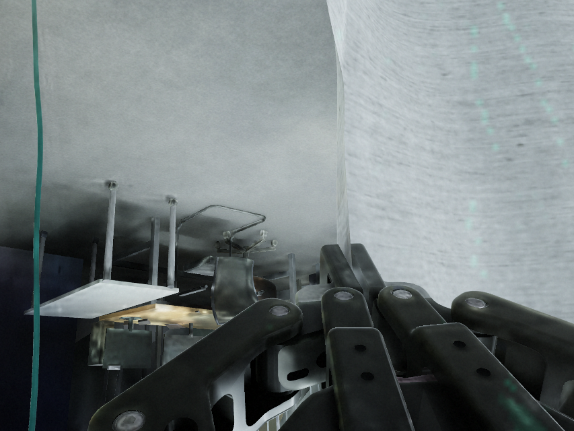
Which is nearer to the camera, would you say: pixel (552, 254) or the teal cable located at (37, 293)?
pixel (552, 254)
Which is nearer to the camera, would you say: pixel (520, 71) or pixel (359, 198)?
pixel (359, 198)
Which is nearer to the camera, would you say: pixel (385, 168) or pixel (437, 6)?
pixel (385, 168)
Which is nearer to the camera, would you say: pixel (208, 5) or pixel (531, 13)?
pixel (531, 13)
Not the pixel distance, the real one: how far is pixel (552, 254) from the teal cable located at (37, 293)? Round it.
around 49 cm
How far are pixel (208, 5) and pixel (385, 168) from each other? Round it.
around 184 cm
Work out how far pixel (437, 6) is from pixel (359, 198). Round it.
around 16 cm
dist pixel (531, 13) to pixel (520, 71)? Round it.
around 4 cm
